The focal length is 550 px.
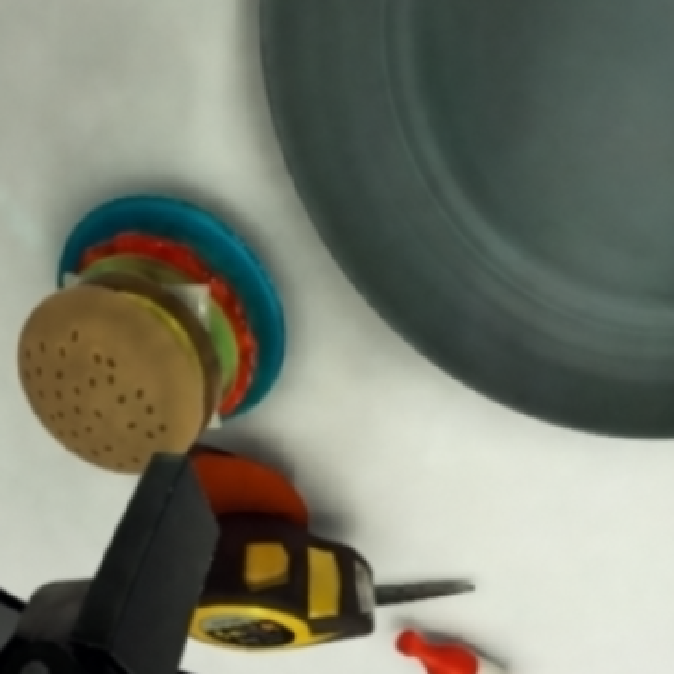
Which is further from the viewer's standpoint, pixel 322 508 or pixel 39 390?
pixel 322 508

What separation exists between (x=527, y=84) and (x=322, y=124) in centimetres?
6.0

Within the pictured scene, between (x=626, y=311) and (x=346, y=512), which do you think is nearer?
(x=626, y=311)

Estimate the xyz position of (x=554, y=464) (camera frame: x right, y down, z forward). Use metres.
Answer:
(0.093, 0.056, 0.222)

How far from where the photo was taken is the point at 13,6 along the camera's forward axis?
160mm

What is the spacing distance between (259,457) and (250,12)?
183mm

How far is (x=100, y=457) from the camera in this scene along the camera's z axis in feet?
0.541

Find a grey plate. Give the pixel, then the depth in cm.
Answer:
(519,139), 14.8 cm

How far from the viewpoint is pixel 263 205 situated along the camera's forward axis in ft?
0.607

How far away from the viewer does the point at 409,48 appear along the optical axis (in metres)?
0.141

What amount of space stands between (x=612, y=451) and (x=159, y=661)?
0.204 m

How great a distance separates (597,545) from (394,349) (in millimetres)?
156

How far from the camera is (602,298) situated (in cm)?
16.9

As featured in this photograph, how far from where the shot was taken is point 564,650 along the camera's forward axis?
309 millimetres

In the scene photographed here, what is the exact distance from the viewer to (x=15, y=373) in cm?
25.4

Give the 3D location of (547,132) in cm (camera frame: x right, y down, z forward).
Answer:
(6.0, -6.1, 14.5)

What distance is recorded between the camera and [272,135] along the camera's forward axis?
0.563ft

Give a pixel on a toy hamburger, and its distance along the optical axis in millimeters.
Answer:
[100,379], 147 millimeters

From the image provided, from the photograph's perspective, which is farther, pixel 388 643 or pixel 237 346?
pixel 388 643

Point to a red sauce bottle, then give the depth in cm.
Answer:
[455,671], 28.9 cm
